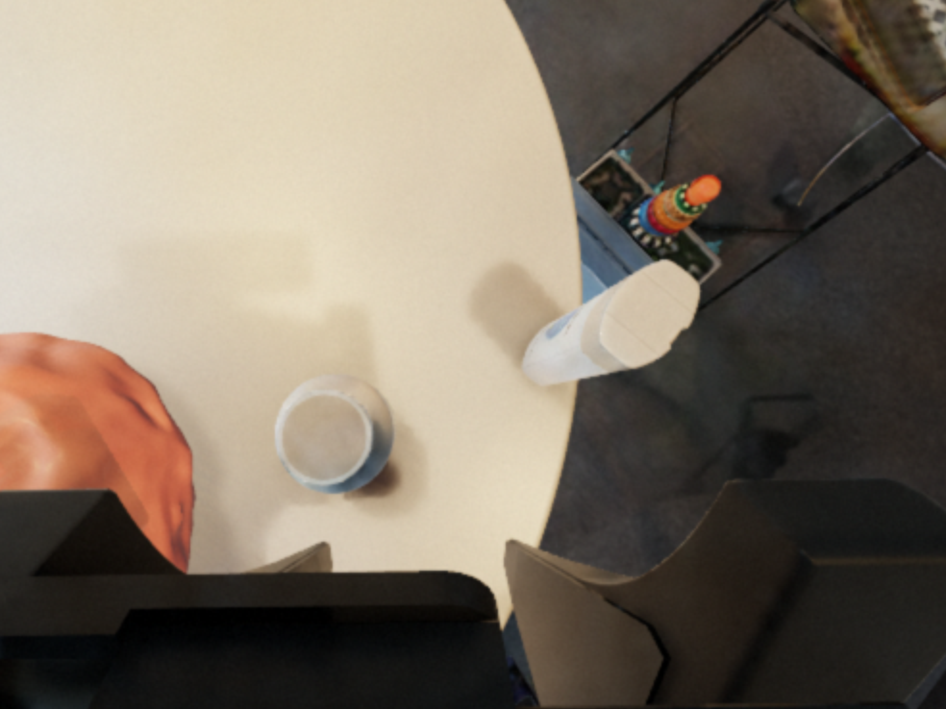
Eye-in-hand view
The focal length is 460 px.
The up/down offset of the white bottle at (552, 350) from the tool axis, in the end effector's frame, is 2.5 cm up.
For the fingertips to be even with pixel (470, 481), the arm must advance 10.8 cm.
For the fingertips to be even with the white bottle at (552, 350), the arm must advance 9.9 cm.
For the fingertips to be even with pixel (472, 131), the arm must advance 23.6 cm.
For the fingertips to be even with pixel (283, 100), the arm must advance 24.7 cm.
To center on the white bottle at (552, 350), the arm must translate right.
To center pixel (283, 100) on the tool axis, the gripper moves 8.8 cm to the left and 14.0 cm up.
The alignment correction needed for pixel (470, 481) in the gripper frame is 3.4 cm to the right and 7.0 cm down.
